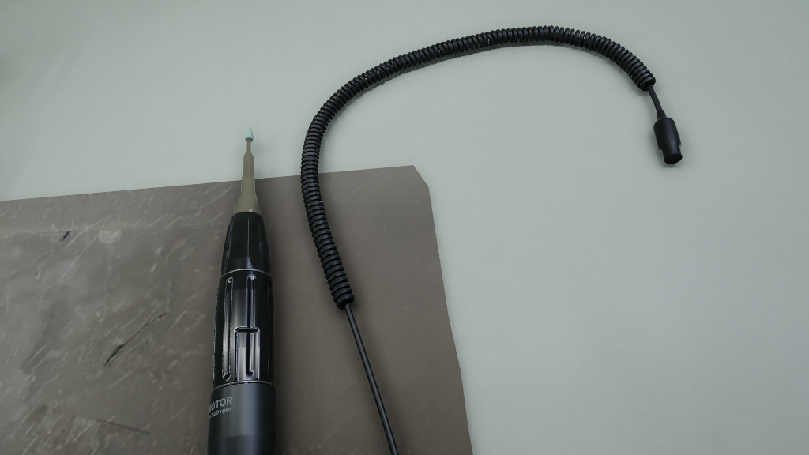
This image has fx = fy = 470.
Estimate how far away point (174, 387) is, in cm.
22.3
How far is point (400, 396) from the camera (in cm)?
20.6
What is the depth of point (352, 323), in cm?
22.0
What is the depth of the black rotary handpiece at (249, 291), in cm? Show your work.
Real size ~ 2.5 cm
Opposite edges: (217, 291), (273, 291)
Apparent size = 273 - 217 = 56 px
Distance from the camera = focal length * real size / apparent size = 470 * 2.5 / 56 = 21.0 cm
